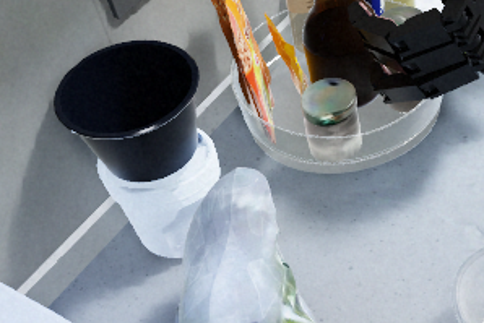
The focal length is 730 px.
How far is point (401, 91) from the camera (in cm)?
80.7
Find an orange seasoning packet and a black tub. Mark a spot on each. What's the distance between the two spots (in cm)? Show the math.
Orange seasoning packet: pixel (254, 86), depth ~ 83.1 cm
Black tub: pixel (133, 103), depth ~ 80.9 cm
Difference across the image ~ 13.4 cm
Depth difference = 83.1 - 80.9 = 2.2 cm
Distance = sqrt(difference across the image**2 + depth difference**2) = sqrt(13.4**2 + 2.2**2) = 13.6 cm
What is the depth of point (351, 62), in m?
0.873
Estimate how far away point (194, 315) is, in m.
0.594
